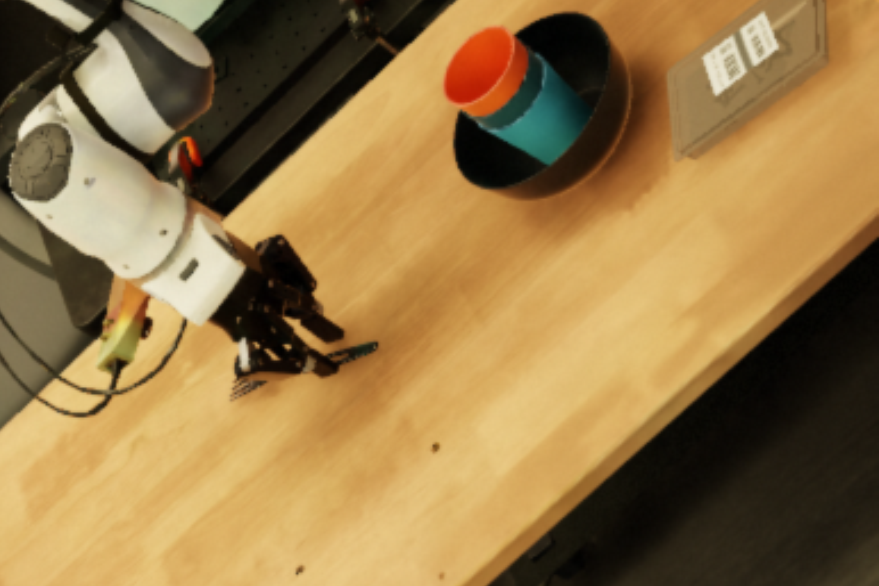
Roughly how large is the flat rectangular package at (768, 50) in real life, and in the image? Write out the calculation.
Actual span ~ 16.3 cm
Edges: (669, 125), (826, 7)
Span in the image = sqrt((826 - 669)**2 + (125 - 7)**2) = 196 px
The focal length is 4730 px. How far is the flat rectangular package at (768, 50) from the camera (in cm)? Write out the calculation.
Distance = focal length * actual span / span in the image = 4730 * 16.3 / 196 = 393.4 cm
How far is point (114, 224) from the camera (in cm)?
387.2
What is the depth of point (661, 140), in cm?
390.9
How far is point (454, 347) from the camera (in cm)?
396.7
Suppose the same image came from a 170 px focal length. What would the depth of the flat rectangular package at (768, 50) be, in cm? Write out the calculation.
Distance = focal length * actual span / span in the image = 170 * 16.3 / 196 = 14.1 cm
